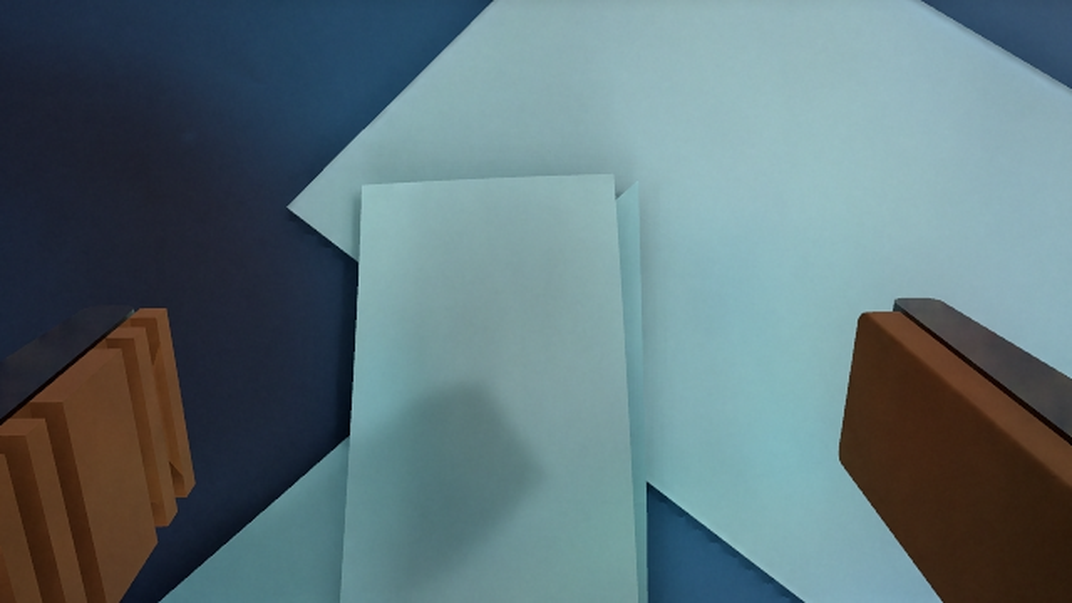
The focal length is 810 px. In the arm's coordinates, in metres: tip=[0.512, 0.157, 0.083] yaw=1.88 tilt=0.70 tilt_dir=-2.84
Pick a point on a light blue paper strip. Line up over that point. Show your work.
Light blue paper strip: at (520, 332)
Going straight down, the gripper lands at: (514, 470)
Offset right in the image ≈ 0.001 m
Offset up in the image ≈ 0.021 m
Image right, in the arm's axes = (cos(yaw), sin(yaw)) = (cos(1.88), sin(1.88)) = (-0.304, 0.953)
Image up, in the arm's axes = (-sin(yaw), cos(yaw)) = (-0.953, -0.304)
Move = offset right × image right + offset up × image up = 0.001 × (-0.304, 0.953) + 0.021 × (-0.953, -0.304) = (-0.020, -0.005) m
Goal = tip + move = (0.512, 0.157) + (-0.020, -0.005) = (0.492, 0.152) m
Distance to move = √((-0.020)² + (-0.005)²) = 0.021 m
Lined up before the move (within 0.02 m)? 0.021 ≥ 0.02, so no
